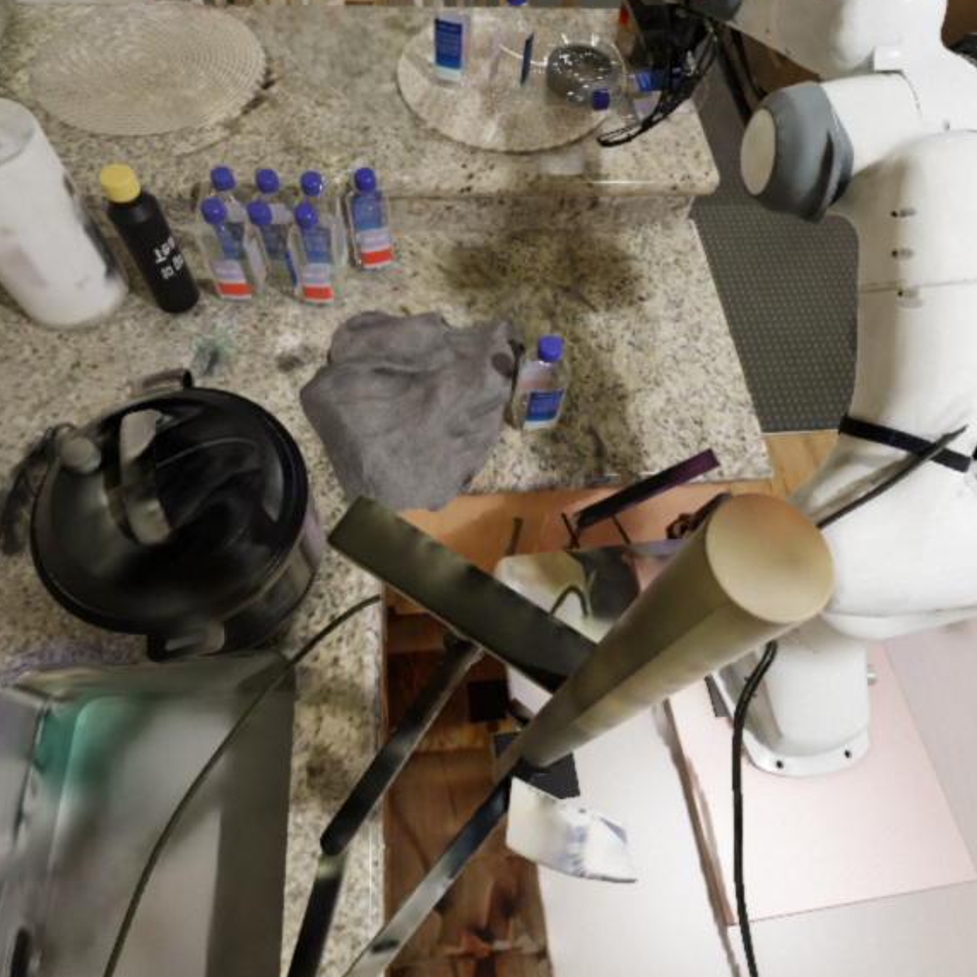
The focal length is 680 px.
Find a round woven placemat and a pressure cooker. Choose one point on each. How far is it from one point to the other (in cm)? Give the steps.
Round woven placemat: pixel (105, 71), depth ~ 113.5 cm
Pressure cooker: pixel (151, 532), depth ~ 60.0 cm
Gap across the image ~ 75.4 cm
Depth gap = 113.5 - 60.0 = 53.5 cm
Distance = sqrt(gap across the image**2 + depth gap**2) = sqrt(75.4**2 + 53.5**2) = 92.5 cm
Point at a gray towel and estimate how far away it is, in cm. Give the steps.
Pixel: (401, 378)
Edges: (299, 394), (499, 424)
Apparent size = sqrt((499 - 299)**2 + (424 - 394)**2) = 202 px
Real size ~ 28.8 cm
Distance from the camera = focal length * real size / apparent size = 680 * 28.8 / 202 = 97.0 cm
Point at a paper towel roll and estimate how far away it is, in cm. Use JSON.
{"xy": [35, 216], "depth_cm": 85.2}
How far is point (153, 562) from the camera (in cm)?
61.5
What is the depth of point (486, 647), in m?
0.363
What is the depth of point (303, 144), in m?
1.080
